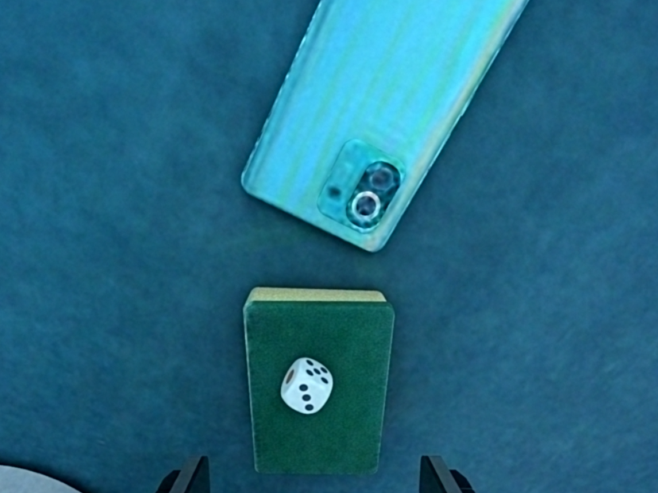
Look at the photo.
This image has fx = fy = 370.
Q1. Find the gripper displacement, left-right and up-down in the camera view, that aligns it with the surface at (638, 158).
A: right 6 inches, down 5 inches
B: left 6 inches, up 5 inches
C: right 6 inches, up 5 inches
D: left 6 inches, down 5 inches
A1. C

Q2. To reach the light blue smartphone, how far do I go left or right, up or down, forward or back?
A: right 2 inches, up 7 inches, forward 1 inch
B: left 2 inches, down 7 inches, forward 1 inch
C: right 2 inches, down 7 inches, forward 1 inch
D: left 2 inches, up 7 inches, forward 1 inch
A2. A

Q3. Aligning with the green sponge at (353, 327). Lateral correction? Vertical correction?
A: right 1 inch, down 2 inches
B: right 1 inch, up 2 inches
A3. B

Q4. Across and up/down, how far is the surface at (407, 80) from where the TCP is pointing?
A: right 1 inch, down 6 inches
B: left 1 inch, down 6 inches
C: left 1 inch, up 6 inches
D: right 1 inch, up 6 inches
A4. D

